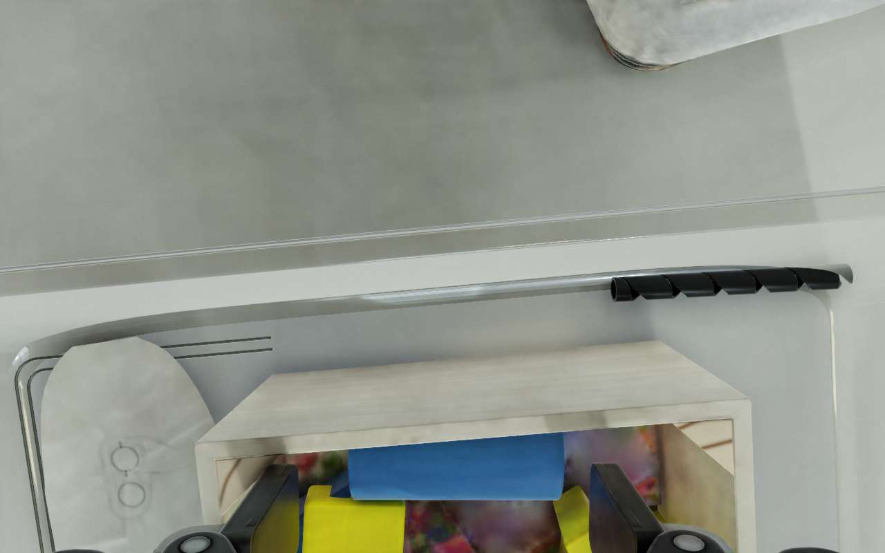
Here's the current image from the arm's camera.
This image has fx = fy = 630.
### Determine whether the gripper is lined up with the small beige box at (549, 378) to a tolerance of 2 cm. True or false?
False.

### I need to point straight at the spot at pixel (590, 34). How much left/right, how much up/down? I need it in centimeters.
The offset is 4.8 cm right and 12.9 cm up.

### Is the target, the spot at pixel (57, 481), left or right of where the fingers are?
Hmm, left.

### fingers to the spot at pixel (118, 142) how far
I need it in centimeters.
I estimate 15.5 cm.

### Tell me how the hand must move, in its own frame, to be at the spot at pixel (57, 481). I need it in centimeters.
Measured from the fingertips in the gripper's frame, the spot at pixel (57, 481) lies 12.5 cm left, 1.5 cm down and 4.0 cm forward.

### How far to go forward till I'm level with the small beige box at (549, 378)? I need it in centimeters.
1.6 cm.

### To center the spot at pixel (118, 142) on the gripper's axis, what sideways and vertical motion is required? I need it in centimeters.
The alignment correction needed for the spot at pixel (118, 142) in the gripper frame is 10.8 cm left and 9.5 cm up.

